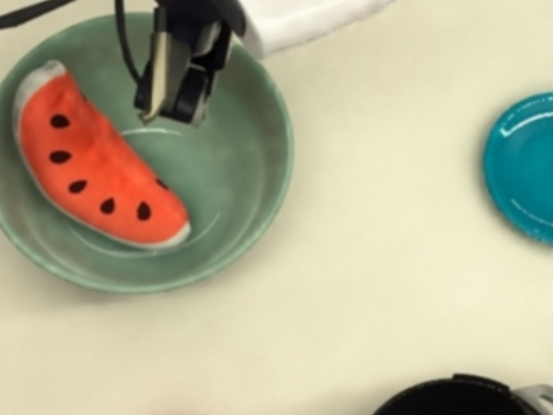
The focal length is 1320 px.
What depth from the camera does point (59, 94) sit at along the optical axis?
698 millimetres

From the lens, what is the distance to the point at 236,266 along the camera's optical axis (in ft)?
2.539

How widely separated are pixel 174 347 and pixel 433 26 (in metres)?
0.268

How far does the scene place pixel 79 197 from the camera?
728 mm

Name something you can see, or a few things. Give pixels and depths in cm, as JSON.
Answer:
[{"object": "watermelon slice toy", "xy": [93, 188], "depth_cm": 72.6}]

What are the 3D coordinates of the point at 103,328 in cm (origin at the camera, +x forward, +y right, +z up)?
(75.6, -9.8, -6.8)

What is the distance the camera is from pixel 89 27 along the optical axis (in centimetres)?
73.5

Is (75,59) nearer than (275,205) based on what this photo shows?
No

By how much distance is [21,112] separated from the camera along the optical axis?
70.1 centimetres

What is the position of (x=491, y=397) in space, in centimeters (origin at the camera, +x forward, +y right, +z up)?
(67.6, 10.9, -9.6)

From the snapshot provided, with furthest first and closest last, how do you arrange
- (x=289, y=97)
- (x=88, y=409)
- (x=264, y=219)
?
(x=289, y=97)
(x=88, y=409)
(x=264, y=219)

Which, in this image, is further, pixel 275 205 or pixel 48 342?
pixel 48 342

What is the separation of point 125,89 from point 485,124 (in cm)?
22.3

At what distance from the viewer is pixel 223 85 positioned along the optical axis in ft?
2.468

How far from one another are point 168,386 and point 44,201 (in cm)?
12.6

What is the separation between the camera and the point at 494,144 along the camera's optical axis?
799 mm

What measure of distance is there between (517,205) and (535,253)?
0.099ft

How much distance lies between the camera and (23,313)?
0.757 m
